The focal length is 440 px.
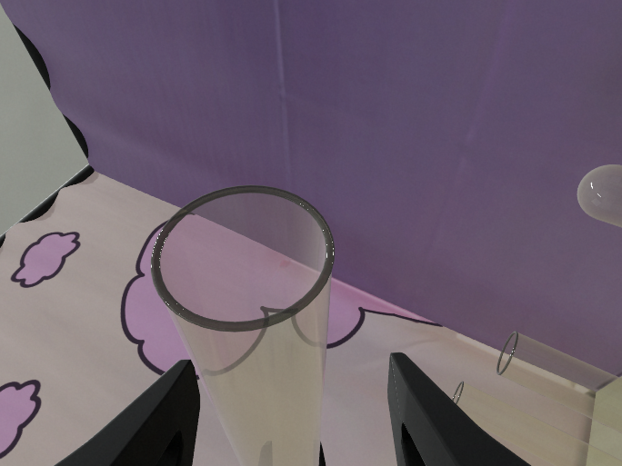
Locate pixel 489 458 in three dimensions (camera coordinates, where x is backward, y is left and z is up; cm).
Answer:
(-6.1, -2.4, -3.1)

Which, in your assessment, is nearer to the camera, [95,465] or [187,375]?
[95,465]

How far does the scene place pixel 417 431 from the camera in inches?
3.06

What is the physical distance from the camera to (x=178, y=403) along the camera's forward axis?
0.291 ft

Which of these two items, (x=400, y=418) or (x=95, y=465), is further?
(x=400, y=418)

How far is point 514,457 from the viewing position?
61mm

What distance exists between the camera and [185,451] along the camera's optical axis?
93 millimetres

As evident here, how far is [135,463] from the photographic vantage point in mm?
69

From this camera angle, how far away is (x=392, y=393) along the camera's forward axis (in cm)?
9.9

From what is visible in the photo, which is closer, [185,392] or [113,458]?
[113,458]

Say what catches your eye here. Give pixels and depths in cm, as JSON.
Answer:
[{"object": "clear empty test tube", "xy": [269, 386], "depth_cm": 5.2}]

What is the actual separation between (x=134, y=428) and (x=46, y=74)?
821 mm

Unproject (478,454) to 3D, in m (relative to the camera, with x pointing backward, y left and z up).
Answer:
(-0.062, -0.023, -0.031)

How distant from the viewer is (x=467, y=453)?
0.062 m

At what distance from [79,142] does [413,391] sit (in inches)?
35.72

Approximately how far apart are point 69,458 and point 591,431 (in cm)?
68.3

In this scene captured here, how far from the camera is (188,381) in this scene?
0.096 metres
